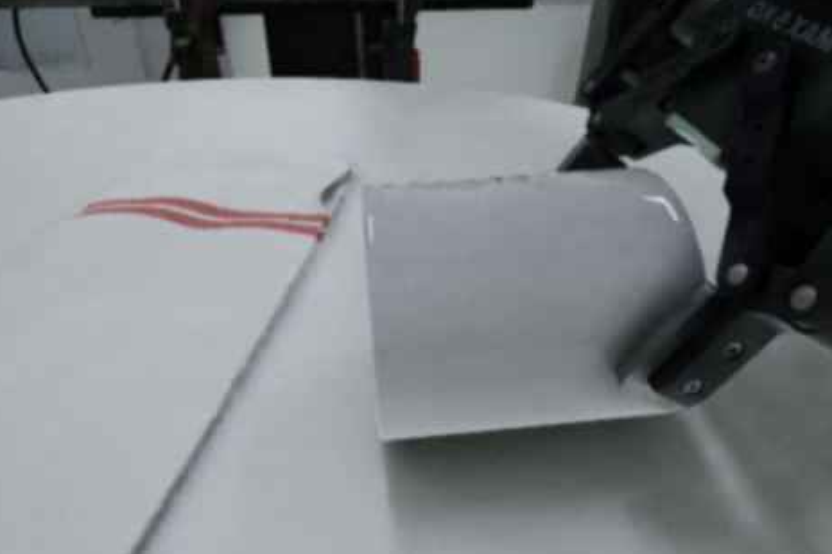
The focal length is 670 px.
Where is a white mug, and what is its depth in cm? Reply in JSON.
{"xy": [486, 320], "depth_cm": 18.2}
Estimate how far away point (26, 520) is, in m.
0.197
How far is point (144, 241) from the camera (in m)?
0.333
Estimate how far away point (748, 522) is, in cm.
19.4
